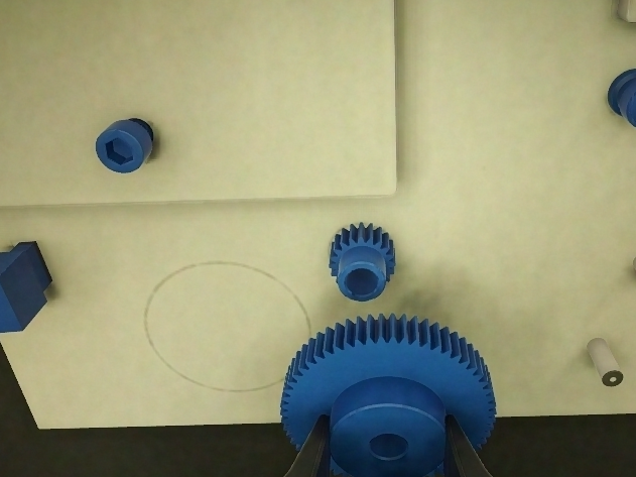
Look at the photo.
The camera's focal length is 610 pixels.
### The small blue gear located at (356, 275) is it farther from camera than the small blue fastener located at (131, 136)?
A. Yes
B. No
A

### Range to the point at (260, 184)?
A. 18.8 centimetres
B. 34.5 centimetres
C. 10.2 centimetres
A

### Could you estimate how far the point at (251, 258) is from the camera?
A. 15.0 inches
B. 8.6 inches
B

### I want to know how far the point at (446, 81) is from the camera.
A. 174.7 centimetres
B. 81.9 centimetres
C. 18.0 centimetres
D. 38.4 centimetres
C

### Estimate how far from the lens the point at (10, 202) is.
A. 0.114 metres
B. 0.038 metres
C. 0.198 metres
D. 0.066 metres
C

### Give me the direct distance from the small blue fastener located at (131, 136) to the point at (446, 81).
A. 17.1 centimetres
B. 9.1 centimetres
B

